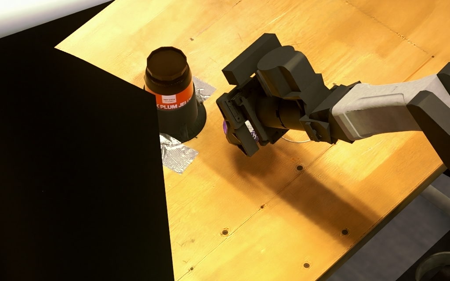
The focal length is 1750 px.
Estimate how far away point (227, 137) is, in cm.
256.3
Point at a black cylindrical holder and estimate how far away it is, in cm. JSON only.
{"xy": [179, 123], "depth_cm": 262.8}
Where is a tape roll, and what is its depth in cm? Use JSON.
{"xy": [439, 259], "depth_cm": 251.0}
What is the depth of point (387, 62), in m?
2.728
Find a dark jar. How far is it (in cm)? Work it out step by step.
Position in the image: (173, 67)
Endpoints: (164, 46), (171, 109)
Span in the image = √((171 − 164)² + (109 − 46)²) = 63 px
Actual span ≈ 9.5 cm
Depth = focal length × actual span ÷ span in the image = 1750 × 9.5 ÷ 63 = 263.9 cm
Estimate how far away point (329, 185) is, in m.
2.591
